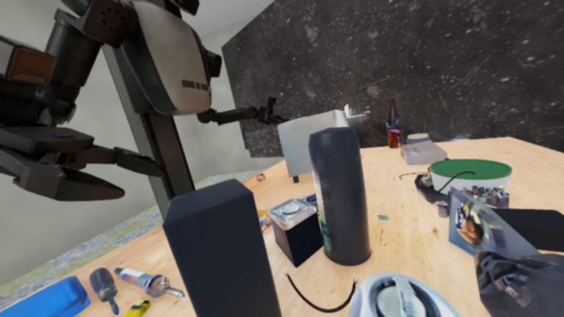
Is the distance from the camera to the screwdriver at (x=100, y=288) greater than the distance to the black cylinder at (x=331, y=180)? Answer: Yes
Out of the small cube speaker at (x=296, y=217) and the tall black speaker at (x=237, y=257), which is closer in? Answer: Measured from the camera, the closer of the small cube speaker at (x=296, y=217) and the tall black speaker at (x=237, y=257) is the tall black speaker.
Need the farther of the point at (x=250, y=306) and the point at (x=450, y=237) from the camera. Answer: Comparing the point at (x=450, y=237) and the point at (x=250, y=306), the more distant object is the point at (x=450, y=237).
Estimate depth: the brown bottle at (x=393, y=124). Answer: The distance from the camera to the brown bottle at (x=393, y=124) is 83.0 cm.
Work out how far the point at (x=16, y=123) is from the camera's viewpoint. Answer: The point at (x=16, y=123) lies at roughly 23.6 cm from the camera.
